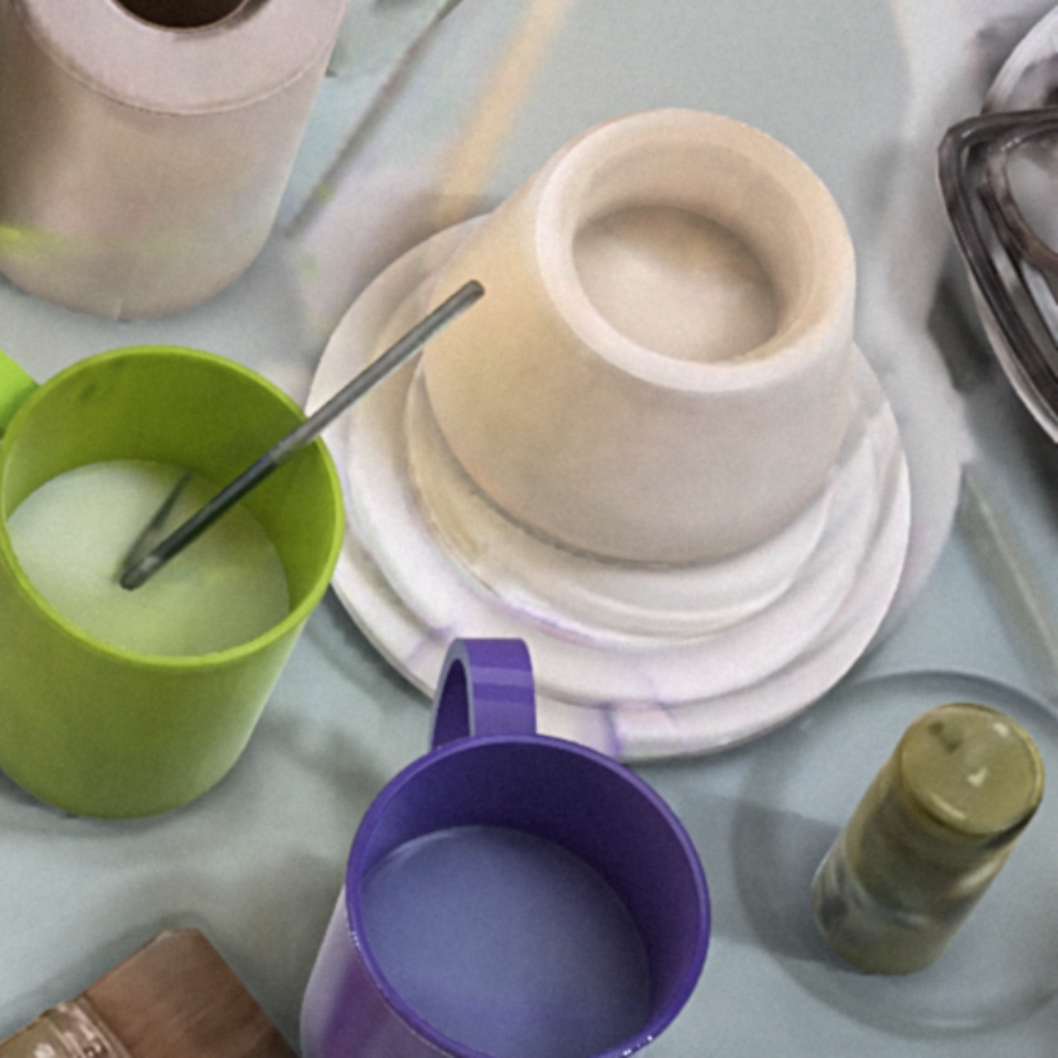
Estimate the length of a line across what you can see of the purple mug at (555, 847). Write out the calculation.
Physical span ≈ 8.1 cm
Opposite edges: (351, 847), (695, 847)
Apparent span = 695 - 351 = 344 px
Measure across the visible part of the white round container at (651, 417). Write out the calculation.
Physical span ≈ 11.3 cm
Opposite edges: (628, 562), (649, 108)
Apparent span = √((649 - 628)² + (562 - 108)²) = 454 px
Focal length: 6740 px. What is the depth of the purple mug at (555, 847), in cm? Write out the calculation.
Depth = focal length × physical span / apparent span = 6740 × 8.1 / 344 = 158.7 cm
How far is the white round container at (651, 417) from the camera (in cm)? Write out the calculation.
Depth = focal length × physical span / apparent span = 6740 × 11.3 / 454 = 167.8 cm
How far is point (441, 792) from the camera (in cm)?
159.2
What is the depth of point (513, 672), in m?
1.59
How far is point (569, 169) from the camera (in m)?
1.65
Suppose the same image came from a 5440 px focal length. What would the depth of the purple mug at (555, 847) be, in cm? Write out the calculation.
Depth = focal length × physical span / apparent span = 5440 × 8.1 / 344 = 128.1 cm
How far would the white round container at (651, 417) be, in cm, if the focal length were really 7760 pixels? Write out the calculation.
Depth = focal length × physical span / apparent span = 7760 × 11.3 / 454 = 193.1 cm
